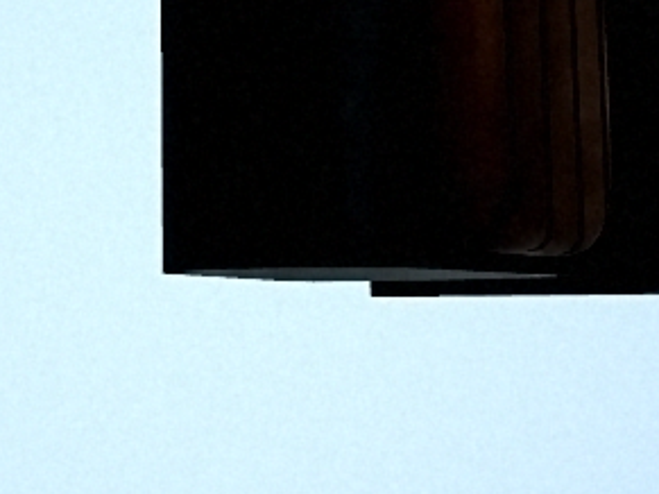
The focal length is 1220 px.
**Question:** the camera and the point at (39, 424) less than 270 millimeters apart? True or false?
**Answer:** True.

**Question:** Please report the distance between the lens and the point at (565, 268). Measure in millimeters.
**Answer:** 61 millimeters.

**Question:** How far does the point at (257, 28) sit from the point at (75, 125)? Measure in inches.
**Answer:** 4.6 inches.

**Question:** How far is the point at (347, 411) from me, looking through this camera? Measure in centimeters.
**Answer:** 17.0 centimeters.

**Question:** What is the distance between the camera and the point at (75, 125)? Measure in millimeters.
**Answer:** 157 millimeters.

